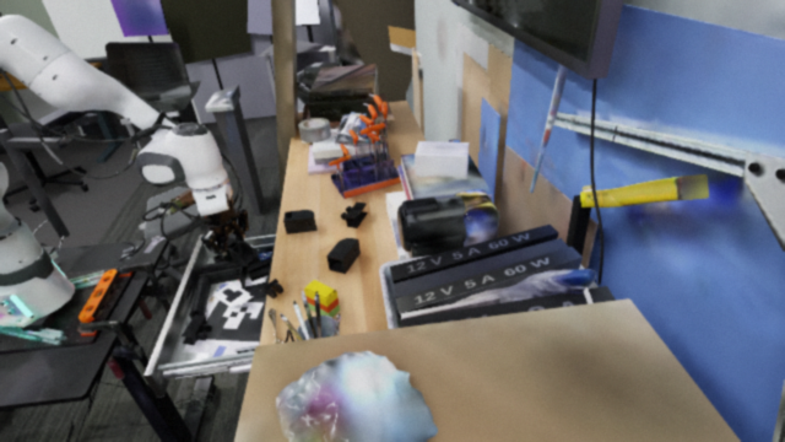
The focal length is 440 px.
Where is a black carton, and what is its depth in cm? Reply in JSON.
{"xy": [494, 247], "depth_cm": 79.8}
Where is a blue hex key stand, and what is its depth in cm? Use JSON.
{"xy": [358, 173], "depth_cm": 131.8}
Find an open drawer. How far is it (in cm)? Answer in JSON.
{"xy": [167, 349], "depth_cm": 113.1}
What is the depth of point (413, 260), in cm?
82.2
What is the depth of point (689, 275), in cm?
75.4
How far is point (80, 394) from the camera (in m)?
0.98
